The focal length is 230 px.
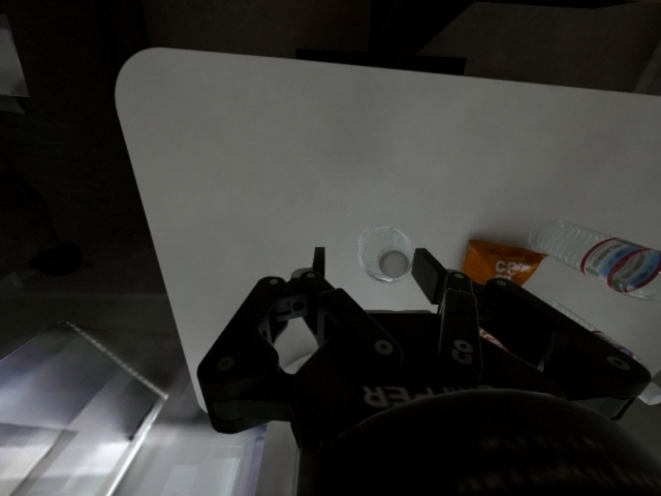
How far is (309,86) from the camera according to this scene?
12.57 inches

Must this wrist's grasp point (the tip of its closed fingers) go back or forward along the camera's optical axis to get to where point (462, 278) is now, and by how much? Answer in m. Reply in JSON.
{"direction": "back", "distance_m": 0.052}

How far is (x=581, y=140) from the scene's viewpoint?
0.363 m

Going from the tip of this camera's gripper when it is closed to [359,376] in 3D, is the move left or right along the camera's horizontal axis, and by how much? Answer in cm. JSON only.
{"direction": "left", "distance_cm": 1.9}

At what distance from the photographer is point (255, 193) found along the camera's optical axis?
378 mm

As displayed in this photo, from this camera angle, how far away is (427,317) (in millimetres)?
96

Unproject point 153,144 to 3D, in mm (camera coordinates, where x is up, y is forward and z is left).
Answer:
(152, 341, 259)

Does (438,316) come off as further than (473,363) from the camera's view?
Yes

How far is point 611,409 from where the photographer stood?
75 mm

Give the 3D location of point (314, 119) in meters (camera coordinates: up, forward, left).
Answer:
(0.186, 0.336, 0.023)

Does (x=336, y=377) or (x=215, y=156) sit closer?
(x=336, y=377)

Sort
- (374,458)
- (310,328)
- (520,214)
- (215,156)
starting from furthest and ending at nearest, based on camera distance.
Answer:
(520,214), (215,156), (310,328), (374,458)

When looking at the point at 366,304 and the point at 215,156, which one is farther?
the point at 366,304

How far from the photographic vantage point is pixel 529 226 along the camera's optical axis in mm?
422

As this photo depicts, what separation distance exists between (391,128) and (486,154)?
15.9cm

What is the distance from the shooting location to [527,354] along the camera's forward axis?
3.99 inches

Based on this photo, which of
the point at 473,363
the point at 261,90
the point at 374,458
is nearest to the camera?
the point at 374,458

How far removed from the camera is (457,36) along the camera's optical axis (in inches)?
35.10

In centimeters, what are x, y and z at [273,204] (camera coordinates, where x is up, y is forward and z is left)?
(7.3, 38.6, 9.5)

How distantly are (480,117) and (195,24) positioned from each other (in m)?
1.068

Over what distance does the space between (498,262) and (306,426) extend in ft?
1.513

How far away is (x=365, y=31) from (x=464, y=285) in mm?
1127

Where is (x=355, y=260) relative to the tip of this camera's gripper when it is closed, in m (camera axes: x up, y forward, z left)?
(-0.019, 0.264, -0.020)

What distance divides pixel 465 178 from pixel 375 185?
0.148 metres

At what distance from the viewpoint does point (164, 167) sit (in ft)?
1.167

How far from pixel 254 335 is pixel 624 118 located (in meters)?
0.589

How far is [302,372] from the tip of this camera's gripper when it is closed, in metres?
0.112
